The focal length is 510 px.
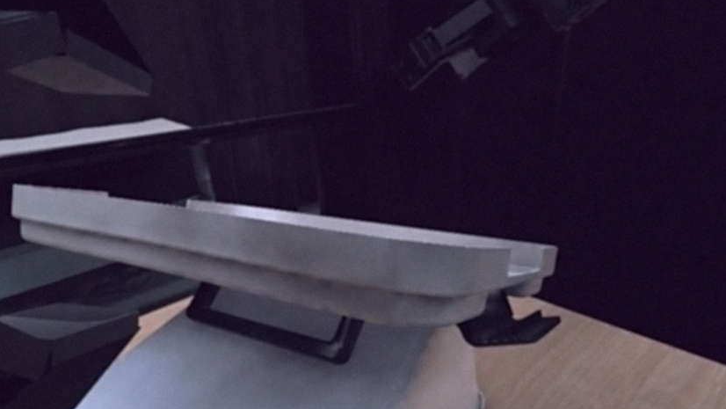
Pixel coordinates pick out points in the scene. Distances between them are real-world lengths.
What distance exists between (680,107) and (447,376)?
3.958 ft

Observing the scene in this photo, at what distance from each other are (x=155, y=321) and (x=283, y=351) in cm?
34.8

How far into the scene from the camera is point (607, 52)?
133.9 centimetres

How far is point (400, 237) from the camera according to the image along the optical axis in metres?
0.34

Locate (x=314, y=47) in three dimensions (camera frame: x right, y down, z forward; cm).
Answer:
(-17.4, -55.9, 185.5)

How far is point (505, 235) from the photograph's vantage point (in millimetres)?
1680

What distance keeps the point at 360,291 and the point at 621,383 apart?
33.4 centimetres

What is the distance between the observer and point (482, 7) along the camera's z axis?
1.424 feet

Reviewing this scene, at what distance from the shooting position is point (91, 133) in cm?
187.6

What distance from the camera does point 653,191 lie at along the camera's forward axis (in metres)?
1.29

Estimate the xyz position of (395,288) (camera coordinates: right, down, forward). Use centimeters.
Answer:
(0.9, 2.4, 14.5)

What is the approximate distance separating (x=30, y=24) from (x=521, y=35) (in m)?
0.45

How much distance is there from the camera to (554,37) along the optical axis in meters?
1.47

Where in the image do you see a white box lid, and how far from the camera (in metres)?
[430, 278], 0.147 metres

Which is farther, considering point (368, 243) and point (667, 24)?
point (667, 24)

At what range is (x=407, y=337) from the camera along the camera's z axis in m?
0.25

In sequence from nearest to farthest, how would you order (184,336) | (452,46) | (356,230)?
1. (184,336)
2. (356,230)
3. (452,46)
